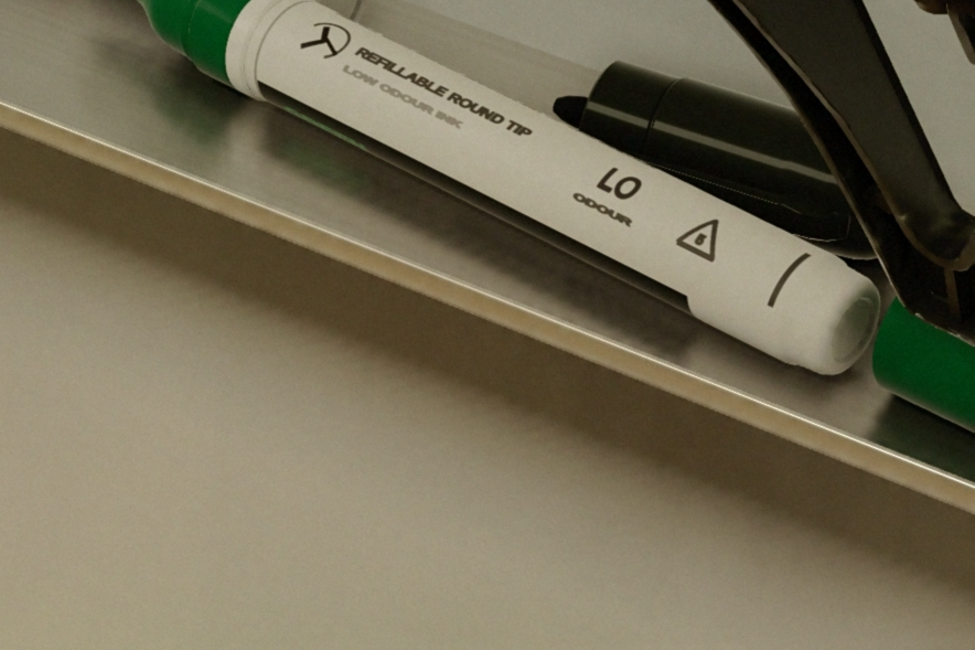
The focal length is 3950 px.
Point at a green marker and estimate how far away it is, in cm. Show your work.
Pixel: (762, 284)
Opposite edges: (453, 195), (503, 94)
Size in pixels = √((503 − 453)² + (195 − 94)²) = 113 px
Real size ≈ 1.4 cm
Depth = focal length × real size ÷ size in pixels = 3950 × 1.4 ÷ 113 = 48.9 cm
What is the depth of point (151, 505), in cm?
65.2
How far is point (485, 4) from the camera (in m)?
0.527
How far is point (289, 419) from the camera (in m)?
0.625
